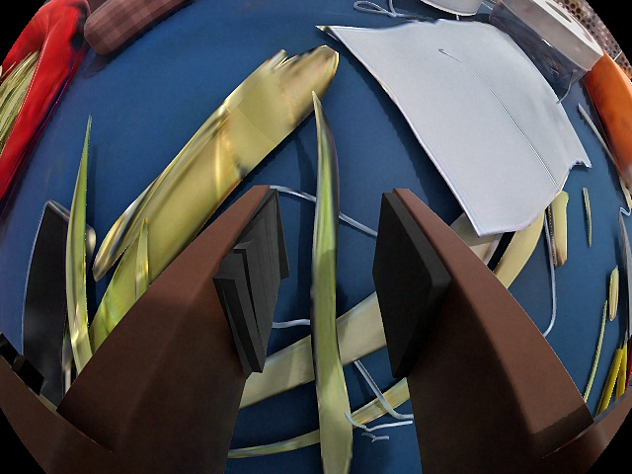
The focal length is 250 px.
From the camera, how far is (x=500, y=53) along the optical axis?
0.362 feet

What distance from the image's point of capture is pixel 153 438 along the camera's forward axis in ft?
0.044

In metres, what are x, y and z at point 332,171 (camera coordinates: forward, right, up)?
(0.089, 0.006, 0.024)

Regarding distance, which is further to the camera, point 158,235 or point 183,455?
point 158,235

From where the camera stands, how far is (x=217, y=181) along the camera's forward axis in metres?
0.094

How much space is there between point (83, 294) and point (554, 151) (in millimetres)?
277

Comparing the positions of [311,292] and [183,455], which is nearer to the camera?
[183,455]

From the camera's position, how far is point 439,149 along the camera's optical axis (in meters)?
0.097

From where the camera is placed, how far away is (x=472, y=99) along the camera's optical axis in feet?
0.352

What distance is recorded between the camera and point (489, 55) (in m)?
0.112

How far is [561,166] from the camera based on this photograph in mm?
92

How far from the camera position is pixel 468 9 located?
12.2cm

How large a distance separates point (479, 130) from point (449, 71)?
47mm

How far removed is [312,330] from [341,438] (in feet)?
0.163

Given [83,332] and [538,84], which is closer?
[83,332]

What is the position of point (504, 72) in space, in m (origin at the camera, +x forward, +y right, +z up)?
(0.108, 0.130, 0.114)
